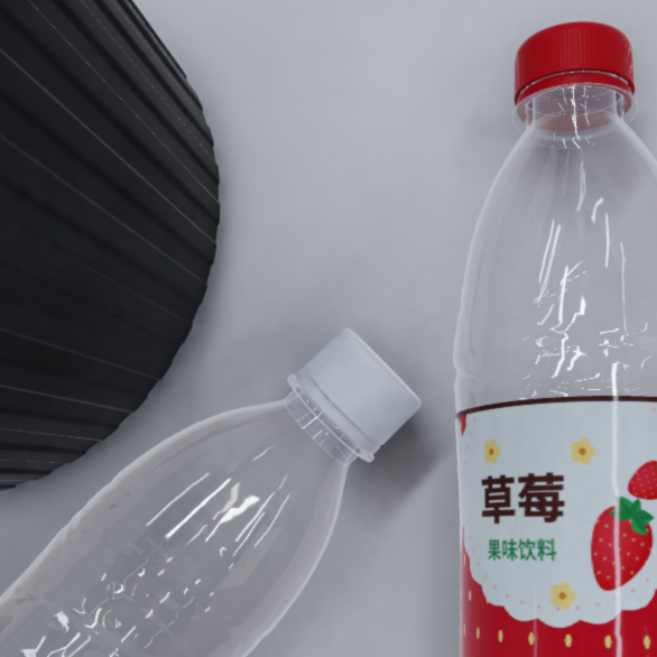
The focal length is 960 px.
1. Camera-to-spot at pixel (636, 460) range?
Somewhere near 20.9 centimetres.
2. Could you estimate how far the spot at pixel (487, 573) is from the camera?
Around 21.9 centimetres.
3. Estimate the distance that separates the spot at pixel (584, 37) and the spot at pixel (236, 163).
Straight line: 12.4 centimetres.
